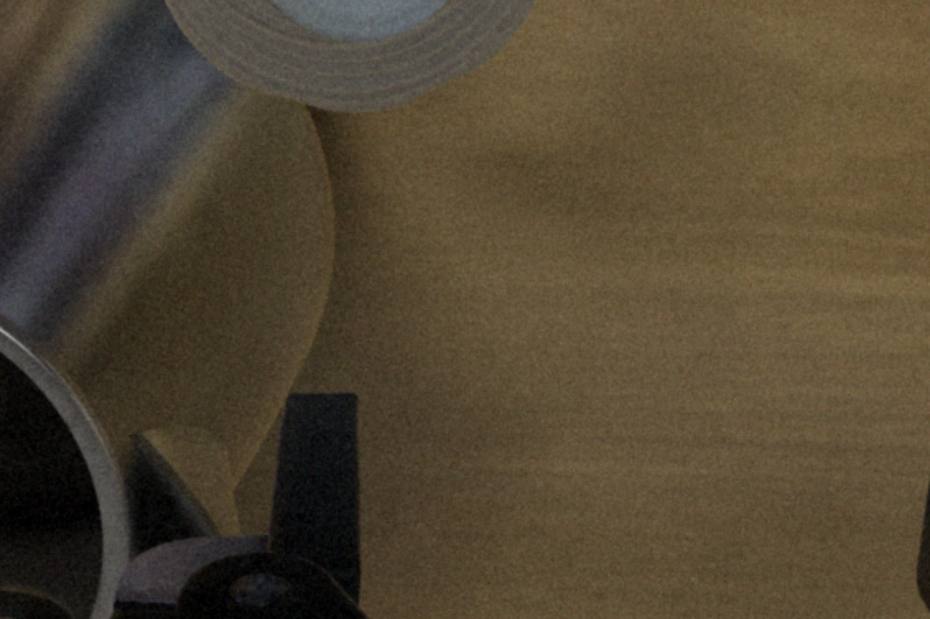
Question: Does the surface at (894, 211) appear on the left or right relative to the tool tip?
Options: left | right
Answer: right

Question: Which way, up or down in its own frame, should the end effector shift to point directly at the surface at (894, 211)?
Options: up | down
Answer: down

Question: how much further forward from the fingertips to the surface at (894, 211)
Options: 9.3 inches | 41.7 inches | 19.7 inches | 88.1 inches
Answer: 9.3 inches

